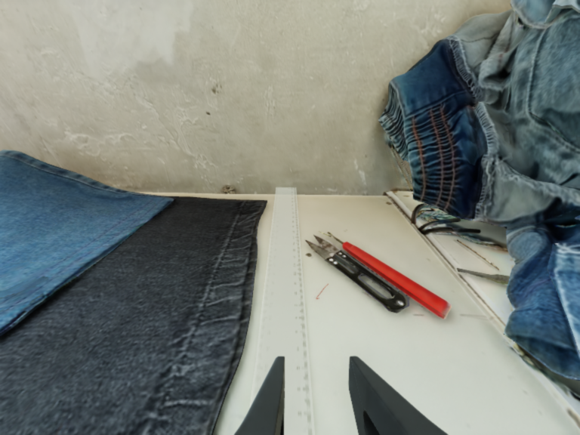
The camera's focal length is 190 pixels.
straight-line distance the point at column 480, row 55 to the small black thread snips near column 328, row 252 (millimeters) = 250
measured distance the red seam ripper near column 393, row 279 to the point at column 158, row 85 (millimeters) = 342
the small black thread snips near column 328, row 252 camera distance (millimeters) = 193
